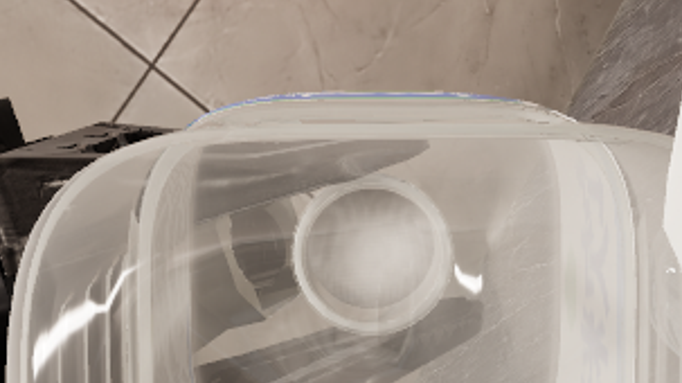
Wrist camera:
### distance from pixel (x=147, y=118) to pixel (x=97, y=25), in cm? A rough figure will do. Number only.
5

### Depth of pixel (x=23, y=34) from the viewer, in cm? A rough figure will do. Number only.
83

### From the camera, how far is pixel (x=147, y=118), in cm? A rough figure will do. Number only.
85

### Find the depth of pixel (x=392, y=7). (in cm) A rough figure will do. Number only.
93

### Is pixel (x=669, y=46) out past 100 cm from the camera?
No.

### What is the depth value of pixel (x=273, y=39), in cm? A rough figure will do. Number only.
89

